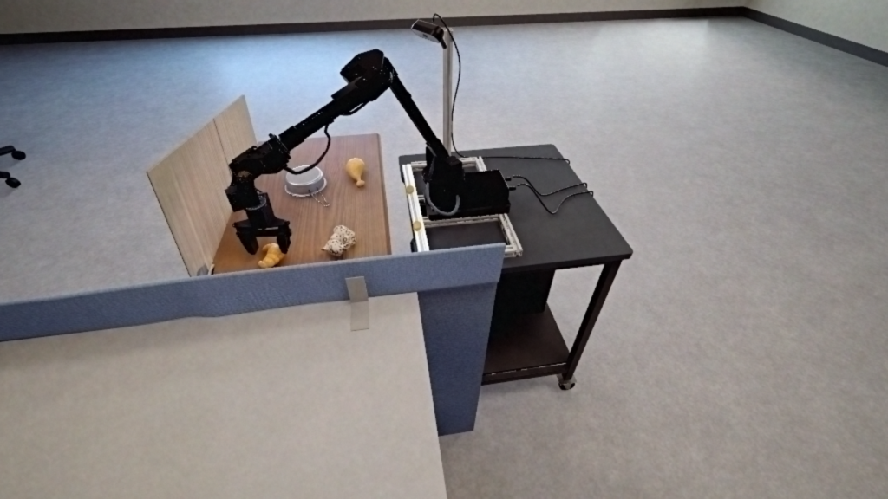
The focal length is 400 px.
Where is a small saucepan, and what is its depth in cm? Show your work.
Position in the image: (316, 181)
Endpoints: (286, 190), (325, 186)
Span in the image = sqrt((325 - 286)**2 + (190 - 186)**2) = 39 px
Real span ~ 9.1 cm
Depth = focal length * real span / span in the image = 400 * 9.1 / 39 = 93.3 cm
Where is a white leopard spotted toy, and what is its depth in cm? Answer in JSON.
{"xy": [347, 236], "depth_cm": 79.8}
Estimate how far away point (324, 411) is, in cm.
54.6
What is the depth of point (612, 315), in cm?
157.6
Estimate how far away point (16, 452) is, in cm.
50.5
